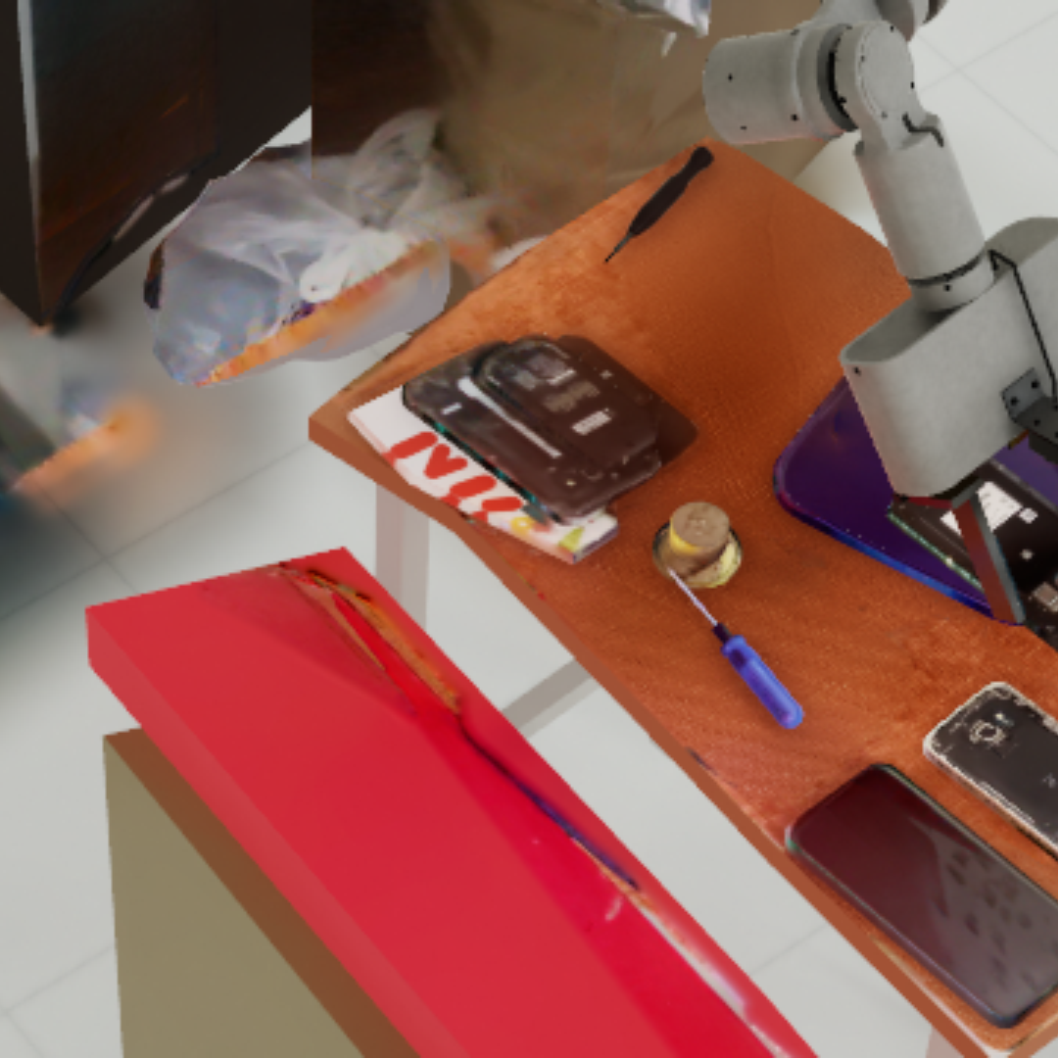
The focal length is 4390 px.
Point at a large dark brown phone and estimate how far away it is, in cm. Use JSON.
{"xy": [480, 409], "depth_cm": 267.9}
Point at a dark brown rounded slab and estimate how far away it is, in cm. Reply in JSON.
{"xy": [580, 407], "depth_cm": 267.2}
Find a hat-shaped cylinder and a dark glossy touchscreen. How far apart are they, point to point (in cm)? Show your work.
Hat-shaped cylinder: at (689, 539), depth ≈ 260.2 cm
Dark glossy touchscreen: at (927, 868), depth ≈ 247.8 cm
Offset in the image plane ≈ 22.4 cm
Depth offset = 260.2 - 247.8 = 12.4 cm
Total distance = √(offset in the image plane² + depth offset²) = √(22.4² + 12.4²) = 25.6 cm
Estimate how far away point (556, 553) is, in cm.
262.7
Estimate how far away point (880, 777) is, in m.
2.518
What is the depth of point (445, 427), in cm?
267.0
